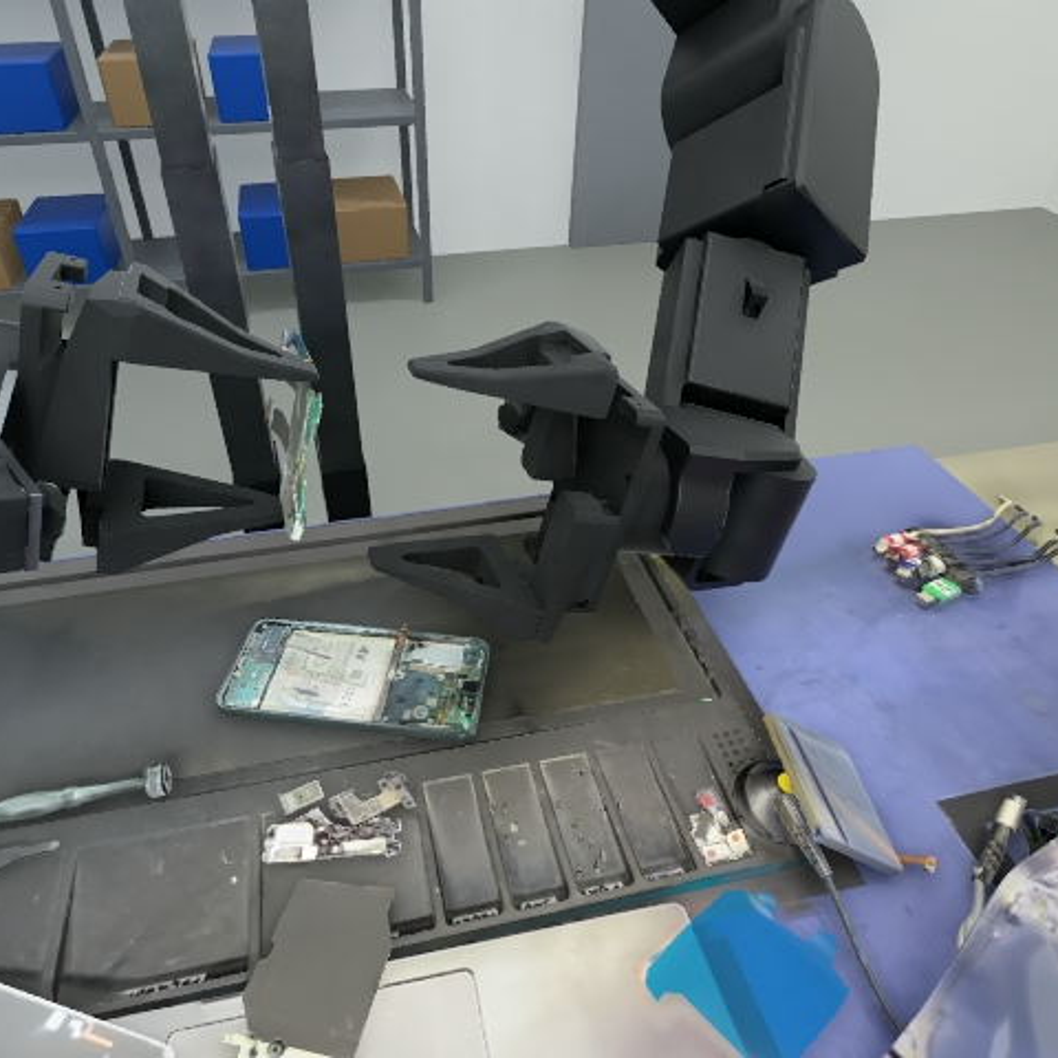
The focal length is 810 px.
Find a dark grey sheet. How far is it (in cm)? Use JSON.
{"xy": [340, 968], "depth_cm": 32.8}
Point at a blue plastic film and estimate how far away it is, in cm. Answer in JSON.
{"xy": [743, 977], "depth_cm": 32.5}
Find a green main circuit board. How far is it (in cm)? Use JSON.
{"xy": [296, 488], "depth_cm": 33.2}
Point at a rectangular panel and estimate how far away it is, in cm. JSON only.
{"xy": [812, 779], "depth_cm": 37.5}
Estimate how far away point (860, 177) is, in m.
0.477
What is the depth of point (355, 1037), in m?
0.306
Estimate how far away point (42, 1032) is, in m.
0.308
